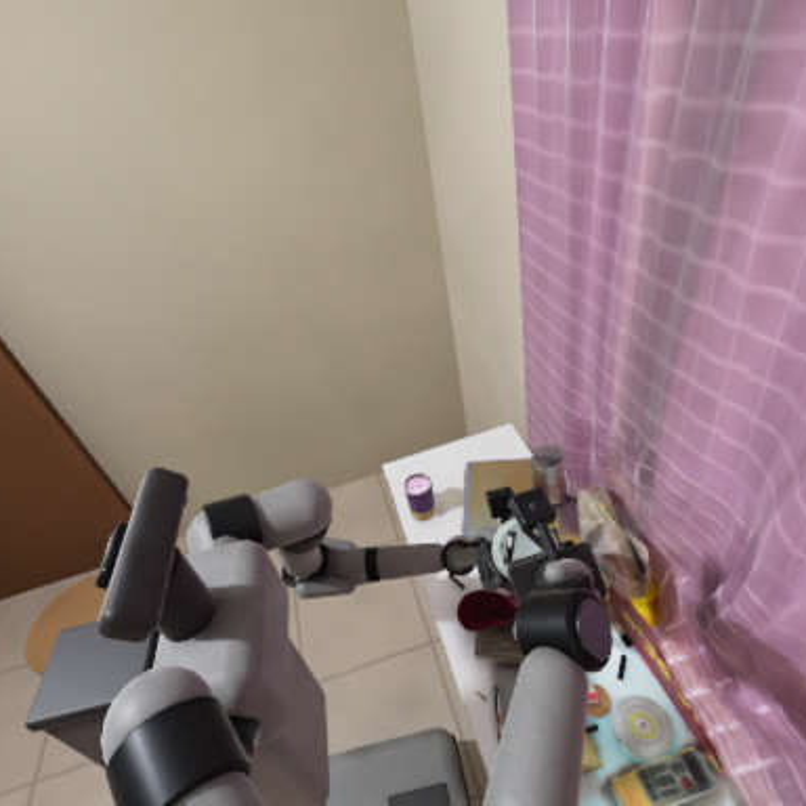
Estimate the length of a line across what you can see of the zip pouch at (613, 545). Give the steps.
Physical span: about 20.9 cm
Edges: (577, 493), (646, 592)
Apparent span = sqrt((646 - 577)^2 + (592 - 493)^2) = 121 px
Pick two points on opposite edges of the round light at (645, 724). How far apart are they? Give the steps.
Physical span: about 9.3 cm
Edges: (623, 747), (663, 707)
Apparent span = sqrt((663 - 623)^2 + (747 - 707)^2) = 57 px
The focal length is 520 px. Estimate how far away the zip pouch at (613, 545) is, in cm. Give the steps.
Depth = focal length * physical span / apparent span = 520 * 20.9 / 121 = 89.8 cm
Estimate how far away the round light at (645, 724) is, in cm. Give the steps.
Depth = focal length * physical span / apparent span = 520 * 9.3 / 57 = 84.8 cm
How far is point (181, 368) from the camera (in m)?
1.894
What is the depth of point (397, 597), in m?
1.939
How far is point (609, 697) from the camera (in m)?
0.891
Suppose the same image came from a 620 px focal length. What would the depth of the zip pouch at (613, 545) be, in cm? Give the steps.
Depth = focal length * physical span / apparent span = 620 * 20.9 / 121 = 107.1 cm
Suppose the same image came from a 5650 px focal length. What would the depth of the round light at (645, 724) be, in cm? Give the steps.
Depth = focal length * physical span / apparent span = 5650 * 9.3 / 57 = 921.8 cm
